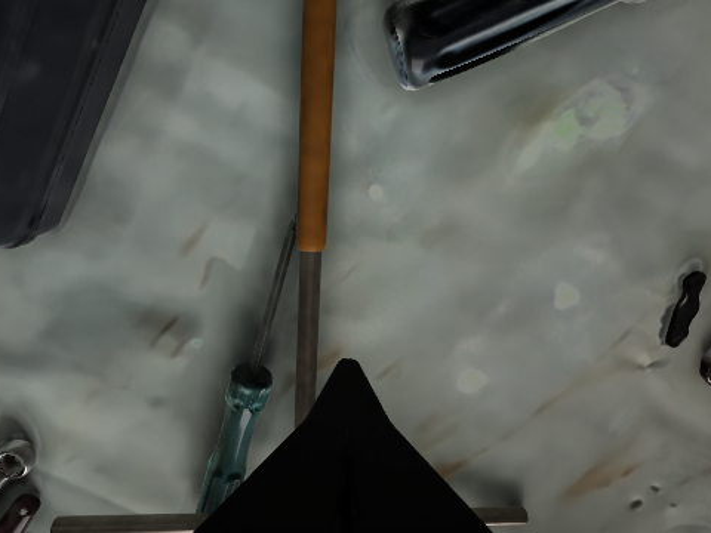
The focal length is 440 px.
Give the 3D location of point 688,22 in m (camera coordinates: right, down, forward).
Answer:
(0.110, -0.081, 0.152)

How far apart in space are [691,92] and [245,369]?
0.19 metres

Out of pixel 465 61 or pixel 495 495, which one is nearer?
pixel 465 61

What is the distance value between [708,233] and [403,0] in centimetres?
13.9

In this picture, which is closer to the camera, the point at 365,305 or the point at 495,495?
the point at 365,305

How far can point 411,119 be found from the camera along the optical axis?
0.16m

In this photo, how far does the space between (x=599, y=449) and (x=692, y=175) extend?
115 millimetres

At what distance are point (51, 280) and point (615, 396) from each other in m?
0.24

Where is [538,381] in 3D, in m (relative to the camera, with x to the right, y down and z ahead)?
(0.075, 0.047, 0.185)

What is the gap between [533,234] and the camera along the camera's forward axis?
0.17 meters

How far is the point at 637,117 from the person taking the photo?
0.522 feet

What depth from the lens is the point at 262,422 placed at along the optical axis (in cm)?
19.0

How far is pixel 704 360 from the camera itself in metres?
0.18

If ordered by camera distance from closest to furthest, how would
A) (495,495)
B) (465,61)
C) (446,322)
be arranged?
(465,61) < (446,322) < (495,495)

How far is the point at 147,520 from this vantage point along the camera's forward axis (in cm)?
17.2

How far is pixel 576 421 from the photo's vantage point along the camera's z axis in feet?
0.62

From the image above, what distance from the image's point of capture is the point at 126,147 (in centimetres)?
16.1
